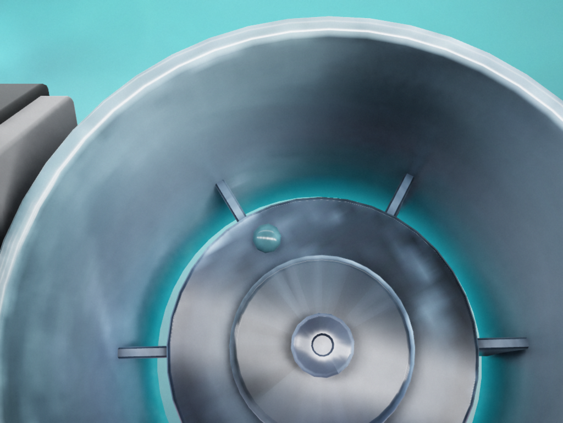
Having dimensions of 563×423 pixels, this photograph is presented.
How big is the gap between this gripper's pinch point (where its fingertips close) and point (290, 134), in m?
0.010

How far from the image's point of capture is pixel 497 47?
0.270m

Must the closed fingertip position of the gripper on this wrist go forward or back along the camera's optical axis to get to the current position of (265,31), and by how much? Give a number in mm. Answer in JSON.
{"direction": "back", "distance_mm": 17}

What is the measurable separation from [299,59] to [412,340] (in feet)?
0.107

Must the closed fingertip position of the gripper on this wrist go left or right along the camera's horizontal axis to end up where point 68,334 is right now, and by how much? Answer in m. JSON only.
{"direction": "left", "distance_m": 0.025}

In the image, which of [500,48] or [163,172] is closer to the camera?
[163,172]

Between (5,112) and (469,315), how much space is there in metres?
0.053

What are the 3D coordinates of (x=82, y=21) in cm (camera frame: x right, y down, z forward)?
(-9.2, -8.8, 28.4)

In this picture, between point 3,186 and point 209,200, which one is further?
point 209,200

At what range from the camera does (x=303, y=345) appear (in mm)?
63

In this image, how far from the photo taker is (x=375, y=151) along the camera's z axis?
0.074 metres

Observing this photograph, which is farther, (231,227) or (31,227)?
(231,227)

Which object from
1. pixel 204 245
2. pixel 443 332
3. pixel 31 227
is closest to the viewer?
pixel 31 227

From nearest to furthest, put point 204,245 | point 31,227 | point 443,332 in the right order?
point 31,227 → point 443,332 → point 204,245

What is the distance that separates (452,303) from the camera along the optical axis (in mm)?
70

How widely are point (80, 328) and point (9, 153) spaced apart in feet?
0.065

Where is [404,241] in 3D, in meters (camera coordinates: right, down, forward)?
(0.014, 0.004, 0.072)

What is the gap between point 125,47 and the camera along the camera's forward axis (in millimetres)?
279

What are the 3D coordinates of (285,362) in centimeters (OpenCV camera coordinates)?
(0.0, 1.6, 6.6)

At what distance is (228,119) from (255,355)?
26 millimetres

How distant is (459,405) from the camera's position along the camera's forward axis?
67 mm

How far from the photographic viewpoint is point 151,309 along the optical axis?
0.086m

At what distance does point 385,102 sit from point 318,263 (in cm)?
1.9

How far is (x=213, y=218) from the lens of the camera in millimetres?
89

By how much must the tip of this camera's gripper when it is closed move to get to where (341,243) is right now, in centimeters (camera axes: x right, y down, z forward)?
(0.3, 0.4, 0.5)

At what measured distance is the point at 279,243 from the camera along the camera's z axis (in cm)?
7.1
